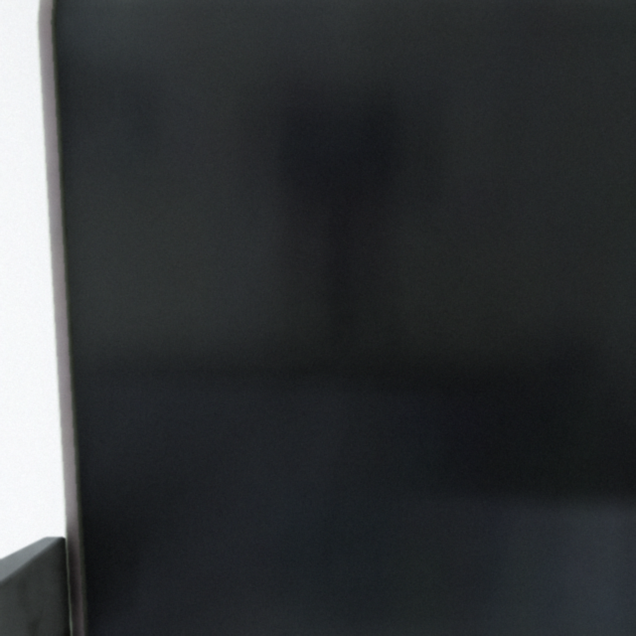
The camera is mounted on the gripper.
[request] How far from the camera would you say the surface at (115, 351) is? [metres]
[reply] About 0.094 metres.
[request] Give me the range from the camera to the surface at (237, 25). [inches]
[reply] About 3.5 inches.
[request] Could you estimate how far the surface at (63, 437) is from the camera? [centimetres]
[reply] About 9.5 centimetres.
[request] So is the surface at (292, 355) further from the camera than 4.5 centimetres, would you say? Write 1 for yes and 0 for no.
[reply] 1
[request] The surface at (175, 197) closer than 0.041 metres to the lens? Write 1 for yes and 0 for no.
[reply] 0
